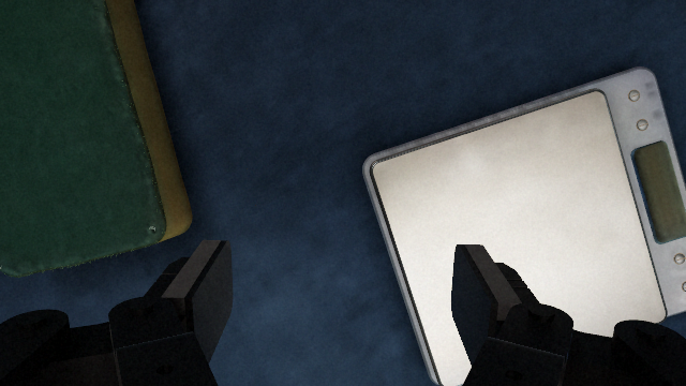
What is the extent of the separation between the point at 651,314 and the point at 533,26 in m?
0.127

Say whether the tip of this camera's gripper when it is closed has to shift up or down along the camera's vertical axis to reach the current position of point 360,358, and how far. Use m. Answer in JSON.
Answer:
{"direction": "down", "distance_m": 0.050}

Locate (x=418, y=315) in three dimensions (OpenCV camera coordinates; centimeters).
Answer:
(3.1, 5.0, 22.1)

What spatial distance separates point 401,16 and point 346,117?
4.7 centimetres

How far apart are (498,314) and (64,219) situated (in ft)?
0.547

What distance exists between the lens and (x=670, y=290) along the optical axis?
227mm

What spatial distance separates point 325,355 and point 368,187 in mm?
78

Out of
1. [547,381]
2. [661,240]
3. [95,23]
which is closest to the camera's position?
[547,381]

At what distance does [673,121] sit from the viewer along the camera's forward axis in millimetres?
230

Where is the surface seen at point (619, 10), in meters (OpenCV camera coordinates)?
(0.114, -0.076, 0.226)

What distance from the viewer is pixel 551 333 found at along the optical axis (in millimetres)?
101

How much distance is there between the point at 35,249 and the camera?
208 mm

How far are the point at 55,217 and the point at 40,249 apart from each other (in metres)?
0.014

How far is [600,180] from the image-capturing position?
0.215 m

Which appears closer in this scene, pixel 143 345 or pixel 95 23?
pixel 143 345

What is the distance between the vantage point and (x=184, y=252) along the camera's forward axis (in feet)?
0.776

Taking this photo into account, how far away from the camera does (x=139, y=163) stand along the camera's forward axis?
205 millimetres

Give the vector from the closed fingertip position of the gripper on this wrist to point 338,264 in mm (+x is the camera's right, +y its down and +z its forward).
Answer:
(-2, 8, 85)

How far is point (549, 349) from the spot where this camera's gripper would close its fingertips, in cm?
6.7

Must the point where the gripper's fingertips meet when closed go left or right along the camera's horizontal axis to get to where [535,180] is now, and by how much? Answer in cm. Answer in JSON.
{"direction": "right", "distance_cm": 7.6}

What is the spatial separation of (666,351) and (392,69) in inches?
6.27

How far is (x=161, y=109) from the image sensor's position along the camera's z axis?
0.227 m

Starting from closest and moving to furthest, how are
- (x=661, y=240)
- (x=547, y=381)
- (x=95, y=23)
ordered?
(x=547, y=381)
(x=95, y=23)
(x=661, y=240)

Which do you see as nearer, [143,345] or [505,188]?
[143,345]

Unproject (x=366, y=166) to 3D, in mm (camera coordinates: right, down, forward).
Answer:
(9, -11, 223)

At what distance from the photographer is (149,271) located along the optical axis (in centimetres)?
23.8
